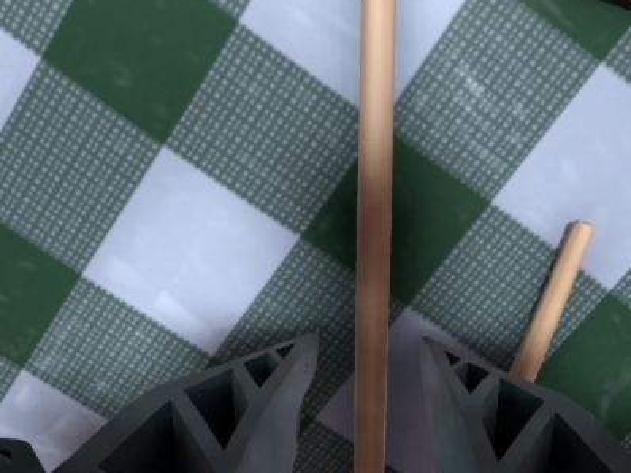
Prompt: Is the wooden chopstick at x=381, y=121 farther from the camera than the spot at pixel x=268, y=421? Return JSON.
Response: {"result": true}

Prompt: Is the spot at pixel x=378, y=276 farther from the camera than the spot at pixel x=544, y=399? Return JSON.
Response: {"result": true}

Prompt: Is the spot at pixel x=235, y=467 farther from the camera than the spot at pixel x=279, y=462? Return JSON.
Response: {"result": false}

Prompt: Give the 3D distance separating the spot at pixel x=544, y=399 and the wooden chopstick at x=381, y=121. (in millimeters) Return JSON.
Response: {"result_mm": 52}

Prompt: Work out how far the spot at pixel x=217, y=378 is from the spot at pixel x=235, y=467. (in millimeters) Return JSON.
Response: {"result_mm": 25}

